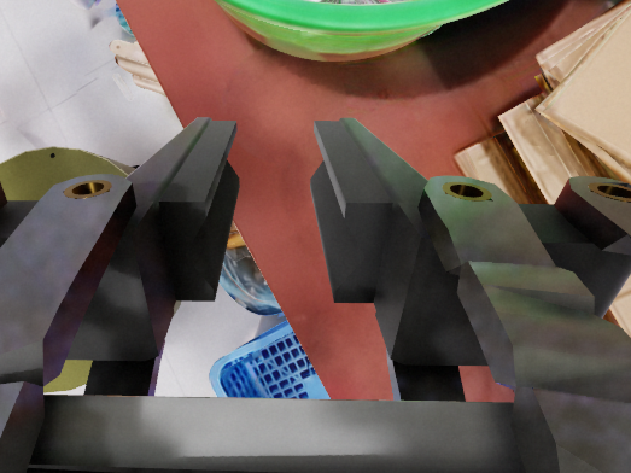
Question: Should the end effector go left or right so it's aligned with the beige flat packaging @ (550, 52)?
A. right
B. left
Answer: A

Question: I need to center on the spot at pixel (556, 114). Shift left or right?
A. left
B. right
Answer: B

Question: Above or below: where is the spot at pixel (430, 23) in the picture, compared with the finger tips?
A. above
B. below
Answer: A

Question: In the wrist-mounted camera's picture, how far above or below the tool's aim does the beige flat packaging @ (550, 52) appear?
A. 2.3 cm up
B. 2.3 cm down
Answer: A

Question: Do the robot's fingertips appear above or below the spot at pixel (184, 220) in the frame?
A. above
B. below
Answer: A

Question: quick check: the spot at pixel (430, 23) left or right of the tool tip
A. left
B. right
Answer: B

